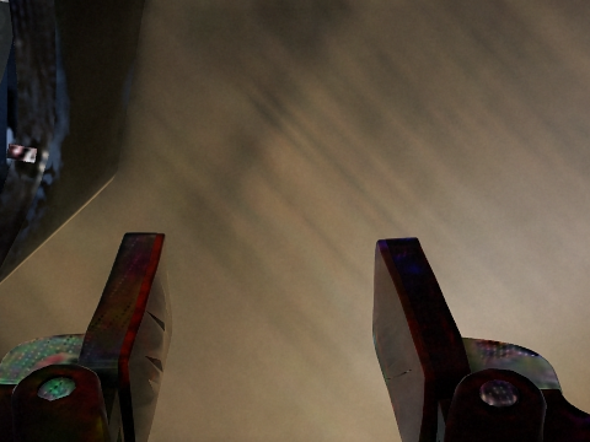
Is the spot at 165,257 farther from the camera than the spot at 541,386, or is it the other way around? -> the spot at 165,257
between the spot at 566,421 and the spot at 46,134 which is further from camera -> the spot at 46,134
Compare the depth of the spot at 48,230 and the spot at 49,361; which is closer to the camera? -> the spot at 49,361
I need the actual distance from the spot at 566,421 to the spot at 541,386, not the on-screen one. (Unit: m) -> 0.008 m
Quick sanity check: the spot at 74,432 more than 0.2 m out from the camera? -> no
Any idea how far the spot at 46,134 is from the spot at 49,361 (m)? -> 0.129 m
